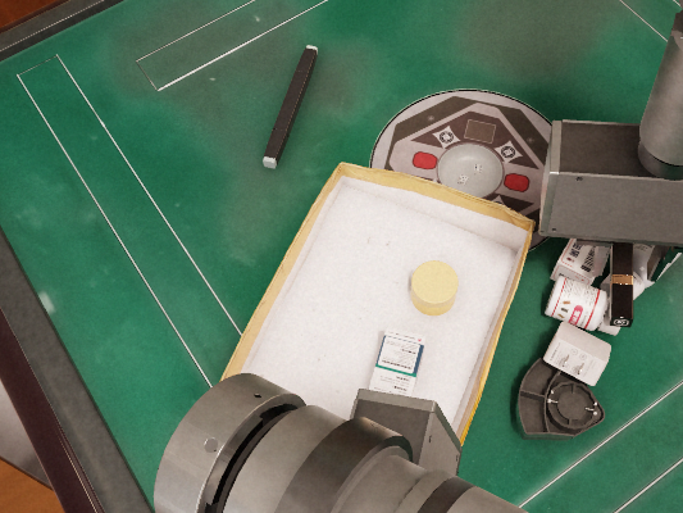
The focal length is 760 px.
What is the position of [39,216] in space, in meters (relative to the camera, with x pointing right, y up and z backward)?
(-0.292, 0.039, -0.746)

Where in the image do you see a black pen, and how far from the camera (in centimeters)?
[292,91], 77.7 centimeters

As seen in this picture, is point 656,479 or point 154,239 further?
point 154,239

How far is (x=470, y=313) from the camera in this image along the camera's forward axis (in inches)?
26.53

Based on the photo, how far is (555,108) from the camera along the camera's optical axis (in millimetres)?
771

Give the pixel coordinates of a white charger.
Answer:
(586, 350)

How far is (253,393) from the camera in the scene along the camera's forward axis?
23.8cm

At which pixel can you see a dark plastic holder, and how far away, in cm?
(552, 391), 61.4 cm

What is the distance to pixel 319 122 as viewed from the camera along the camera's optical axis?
2.552 ft

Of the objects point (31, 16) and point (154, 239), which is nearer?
point (154, 239)

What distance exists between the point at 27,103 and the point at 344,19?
13.65 inches

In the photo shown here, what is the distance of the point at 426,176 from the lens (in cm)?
74.2

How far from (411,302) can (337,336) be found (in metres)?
0.07

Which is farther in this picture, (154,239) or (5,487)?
(5,487)

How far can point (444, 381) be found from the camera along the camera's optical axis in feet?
2.13

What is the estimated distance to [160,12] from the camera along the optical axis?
85.6 centimetres

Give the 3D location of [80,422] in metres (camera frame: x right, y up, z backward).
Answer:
(-0.217, -0.138, -0.642)

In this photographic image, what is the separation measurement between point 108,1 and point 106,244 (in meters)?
0.30

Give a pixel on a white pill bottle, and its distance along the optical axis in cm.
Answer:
(593, 304), 63.6 cm

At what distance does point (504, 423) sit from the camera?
0.63 meters

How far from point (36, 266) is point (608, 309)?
0.52 m
